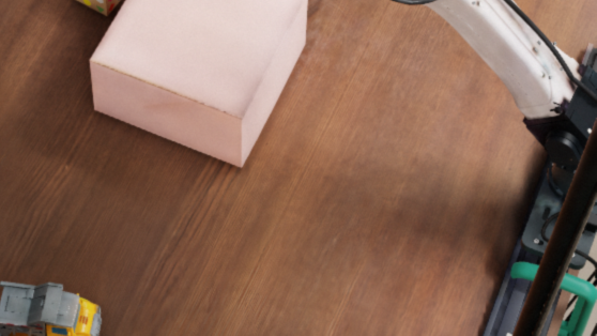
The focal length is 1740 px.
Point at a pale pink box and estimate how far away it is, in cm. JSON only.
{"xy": [169, 36], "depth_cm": 188.9}
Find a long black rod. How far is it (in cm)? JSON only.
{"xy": [545, 306], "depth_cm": 156.1}
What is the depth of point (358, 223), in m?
1.874
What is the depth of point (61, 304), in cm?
173.6
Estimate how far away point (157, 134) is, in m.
1.932
